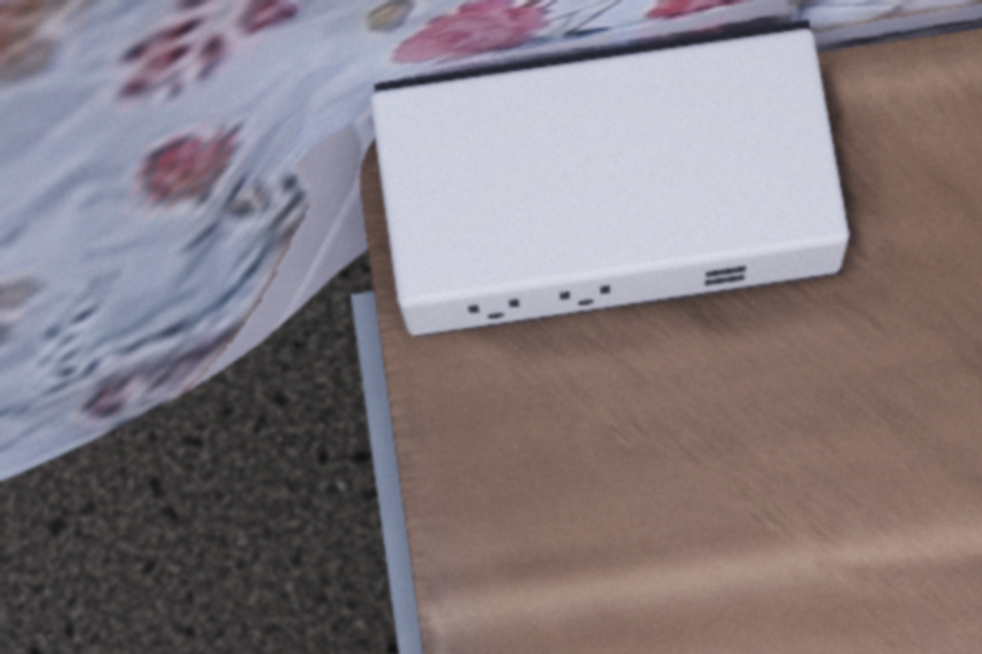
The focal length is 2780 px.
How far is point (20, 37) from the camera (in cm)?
72.1
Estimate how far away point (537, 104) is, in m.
0.87
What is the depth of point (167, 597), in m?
1.75
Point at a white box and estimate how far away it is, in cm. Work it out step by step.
Location: (645, 213)
Edges: (385, 211), (832, 145)
Size in the image = sqrt((832 - 385)^2 + (211 - 145)^2) = 452 px
True size ≈ 14.1 cm
Distance = focal length * true size / size in the image = 2780 * 14.1 / 452 = 86.7 cm
